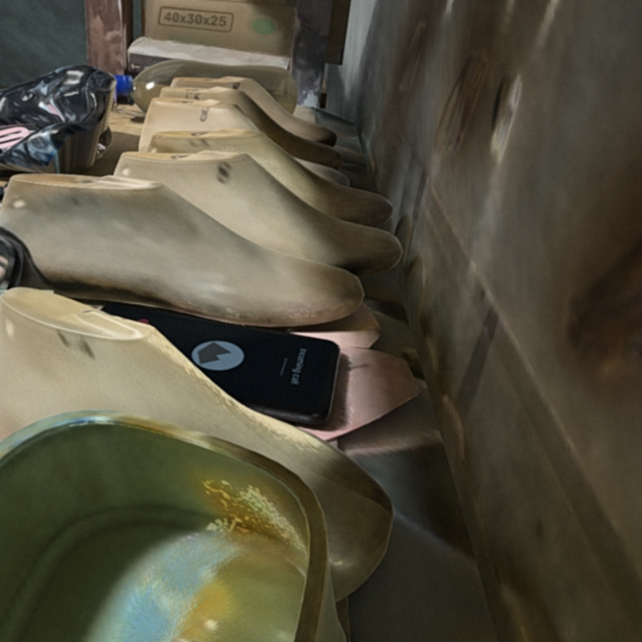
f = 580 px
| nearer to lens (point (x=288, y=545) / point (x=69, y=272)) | Point (x=288, y=545) |
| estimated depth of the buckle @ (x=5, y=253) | 36.7 centimetres |
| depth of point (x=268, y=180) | 44.7 centimetres |
